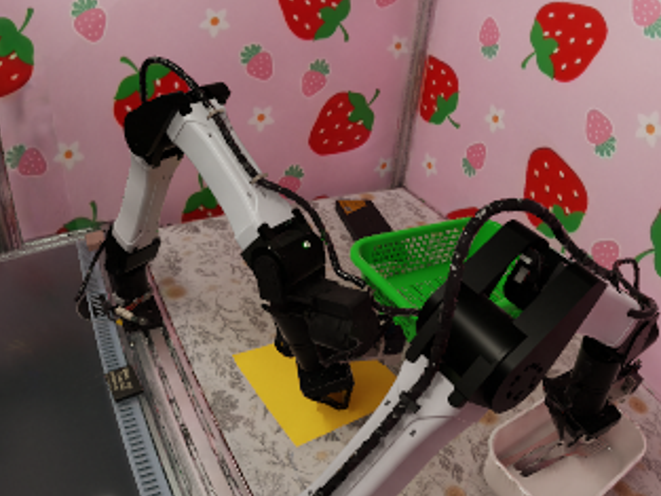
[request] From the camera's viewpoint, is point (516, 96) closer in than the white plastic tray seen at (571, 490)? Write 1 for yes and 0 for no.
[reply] 0
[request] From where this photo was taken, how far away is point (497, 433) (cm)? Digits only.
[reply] 62.7
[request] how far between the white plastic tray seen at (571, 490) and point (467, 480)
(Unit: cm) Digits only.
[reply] 15.4
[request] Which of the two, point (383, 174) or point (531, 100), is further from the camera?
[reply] point (383, 174)
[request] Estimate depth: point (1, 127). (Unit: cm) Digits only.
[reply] 91.2
